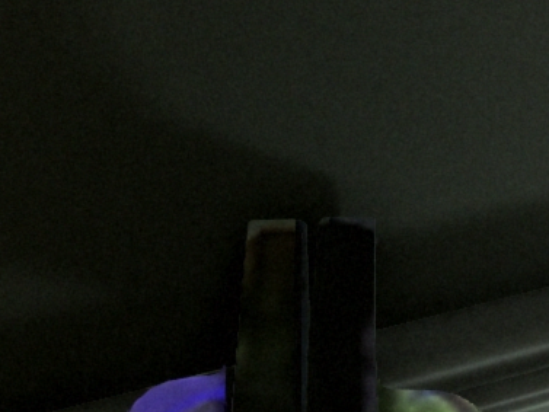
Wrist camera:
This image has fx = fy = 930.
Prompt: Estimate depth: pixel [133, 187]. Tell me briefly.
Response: Around 119 mm.

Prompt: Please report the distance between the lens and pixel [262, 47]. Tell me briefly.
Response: About 113 mm.

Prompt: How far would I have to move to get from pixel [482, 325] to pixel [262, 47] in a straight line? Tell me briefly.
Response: Best guess: 53 mm.

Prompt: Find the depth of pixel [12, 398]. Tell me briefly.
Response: Maybe 132 mm.

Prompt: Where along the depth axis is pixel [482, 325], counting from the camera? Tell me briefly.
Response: 135 mm, roughly.

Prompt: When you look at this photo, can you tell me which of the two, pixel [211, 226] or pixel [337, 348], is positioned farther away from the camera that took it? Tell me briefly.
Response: Pixel [211, 226] is further away.

